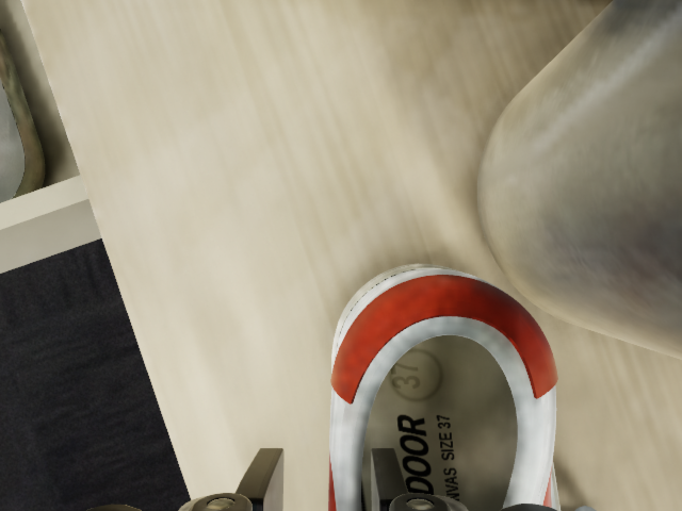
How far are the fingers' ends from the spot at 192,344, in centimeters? approximately 7.2 cm
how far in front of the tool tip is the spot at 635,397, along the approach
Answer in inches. approximately 1.3 in
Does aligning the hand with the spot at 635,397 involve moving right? yes
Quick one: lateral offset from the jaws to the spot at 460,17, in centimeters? right by 4.7 cm
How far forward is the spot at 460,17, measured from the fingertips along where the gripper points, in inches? approximately 0.9 in
